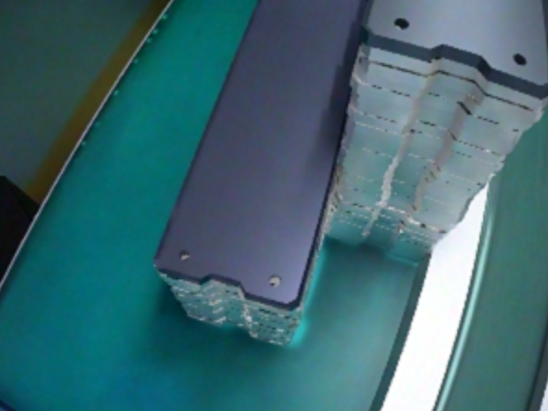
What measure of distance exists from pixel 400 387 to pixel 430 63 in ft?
0.441

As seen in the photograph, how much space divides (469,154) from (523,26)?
4.2 cm

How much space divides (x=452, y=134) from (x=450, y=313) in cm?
9.7

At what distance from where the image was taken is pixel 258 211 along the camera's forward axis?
0.157 metres

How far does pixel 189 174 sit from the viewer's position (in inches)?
6.45

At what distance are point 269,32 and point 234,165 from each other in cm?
6.9

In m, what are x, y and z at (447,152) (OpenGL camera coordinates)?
(0.054, 0.016, -0.135)

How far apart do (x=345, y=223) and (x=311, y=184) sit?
0.048 meters

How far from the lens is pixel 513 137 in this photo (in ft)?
0.377

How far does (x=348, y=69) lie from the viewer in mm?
181

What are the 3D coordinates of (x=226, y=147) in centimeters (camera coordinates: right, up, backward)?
(-1.7, 2.2, -16.8)

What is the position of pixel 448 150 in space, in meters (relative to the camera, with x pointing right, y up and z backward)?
(0.054, 0.017, -0.133)

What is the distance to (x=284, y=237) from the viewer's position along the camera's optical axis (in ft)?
0.501

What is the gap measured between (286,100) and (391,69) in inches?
2.75

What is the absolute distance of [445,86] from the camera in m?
0.113

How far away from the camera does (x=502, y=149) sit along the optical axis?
12.2 centimetres

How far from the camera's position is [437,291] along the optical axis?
0.195 meters

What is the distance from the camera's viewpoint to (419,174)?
0.507ft
